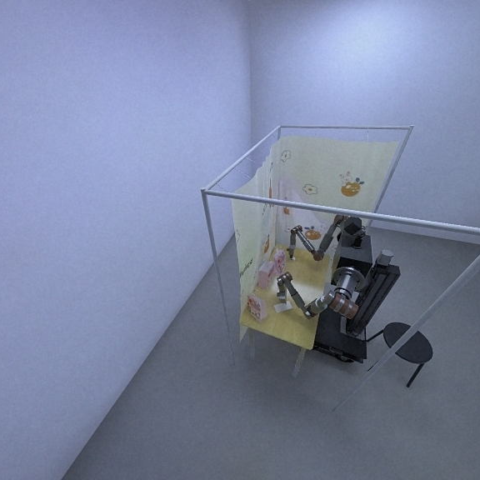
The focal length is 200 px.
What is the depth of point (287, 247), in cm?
222.0
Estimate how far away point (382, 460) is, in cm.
147.9
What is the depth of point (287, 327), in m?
1.533
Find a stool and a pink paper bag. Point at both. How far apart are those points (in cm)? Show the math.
Stool: pixel (418, 351), depth ≈ 160.6 cm
Pink paper bag: pixel (253, 307), depth ≈ 154.1 cm
Offset in the image plane ≈ 135.8 cm
Depth offset = 160.6 - 154.1 = 6.5 cm
Distance = √(offset in the image plane² + depth offset²) = √(135.8² + 6.5²) = 136.0 cm
